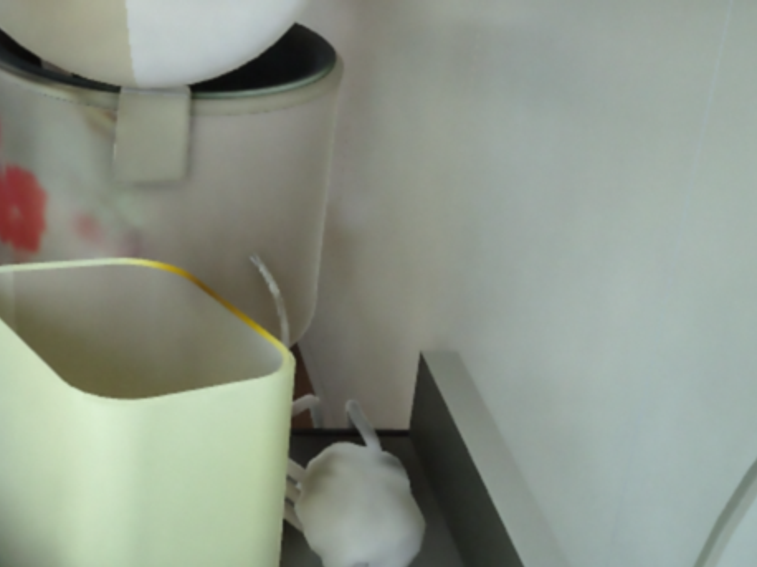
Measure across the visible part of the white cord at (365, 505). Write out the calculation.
True size: about 5.8 cm
Edge pixels: (304, 532), (409, 487)
Apparent size = sqrt((409 - 304)^2 + (532 - 487)^2) = 114 px
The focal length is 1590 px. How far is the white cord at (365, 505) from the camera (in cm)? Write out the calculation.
Depth = focal length * true size / apparent size = 1590 * 5.8 / 114 = 80.9 cm
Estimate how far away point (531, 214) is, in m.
0.79
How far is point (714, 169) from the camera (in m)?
0.58
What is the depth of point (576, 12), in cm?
72.9
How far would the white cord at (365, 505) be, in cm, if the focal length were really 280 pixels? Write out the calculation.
Depth = focal length * true size / apparent size = 280 * 5.8 / 114 = 14.2 cm
